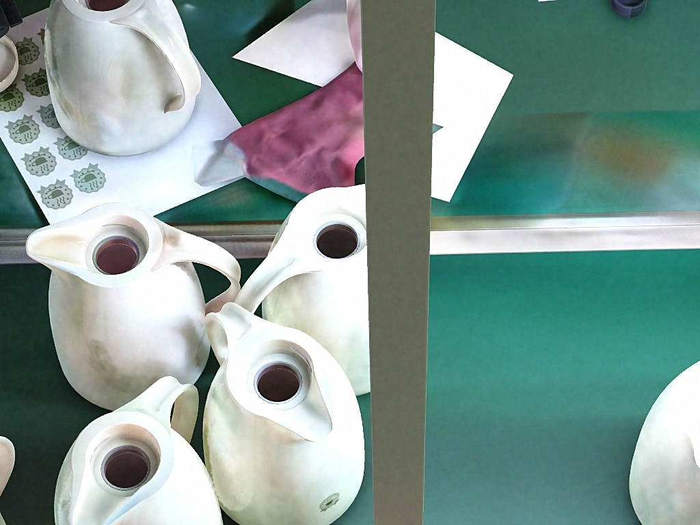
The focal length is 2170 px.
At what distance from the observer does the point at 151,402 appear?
1893 millimetres

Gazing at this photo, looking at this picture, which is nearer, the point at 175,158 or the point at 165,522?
the point at 165,522

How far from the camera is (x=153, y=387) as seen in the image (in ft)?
6.248

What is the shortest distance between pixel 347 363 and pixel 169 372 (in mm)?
170

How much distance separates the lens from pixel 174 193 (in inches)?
87.45

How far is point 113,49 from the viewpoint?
6.943 ft

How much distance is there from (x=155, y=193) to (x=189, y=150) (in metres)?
0.063

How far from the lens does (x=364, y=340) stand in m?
2.019

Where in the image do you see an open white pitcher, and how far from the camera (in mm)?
(125, 77), 2142 mm

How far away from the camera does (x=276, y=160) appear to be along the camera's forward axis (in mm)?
2230

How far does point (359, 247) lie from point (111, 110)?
0.341m

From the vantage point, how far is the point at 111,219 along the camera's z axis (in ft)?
6.533

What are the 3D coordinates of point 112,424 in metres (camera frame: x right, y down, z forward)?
(-0.206, 0.140, 1.877)

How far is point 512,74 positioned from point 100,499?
2.324 feet

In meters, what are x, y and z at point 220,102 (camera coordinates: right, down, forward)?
(-0.136, -0.168, 2.281)

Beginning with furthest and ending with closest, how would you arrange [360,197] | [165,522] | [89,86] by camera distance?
[89,86]
[360,197]
[165,522]

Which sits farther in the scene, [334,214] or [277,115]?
[277,115]

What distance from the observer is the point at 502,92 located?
2282mm
